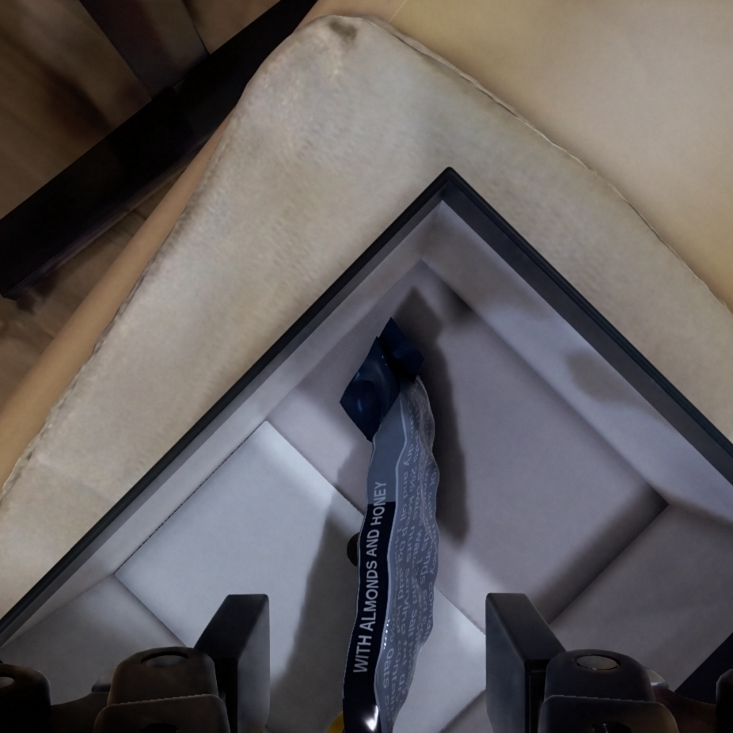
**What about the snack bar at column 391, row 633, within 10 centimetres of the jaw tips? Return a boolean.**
True

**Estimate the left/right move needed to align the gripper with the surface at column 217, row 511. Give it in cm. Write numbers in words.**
Left: five centimetres

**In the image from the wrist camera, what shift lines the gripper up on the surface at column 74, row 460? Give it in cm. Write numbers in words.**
Left: ten centimetres; up: two centimetres

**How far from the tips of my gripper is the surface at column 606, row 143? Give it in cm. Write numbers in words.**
Twenty-one centimetres

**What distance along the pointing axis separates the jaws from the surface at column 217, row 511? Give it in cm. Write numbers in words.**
Thirteen centimetres

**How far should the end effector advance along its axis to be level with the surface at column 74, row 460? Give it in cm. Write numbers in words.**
Thirteen centimetres

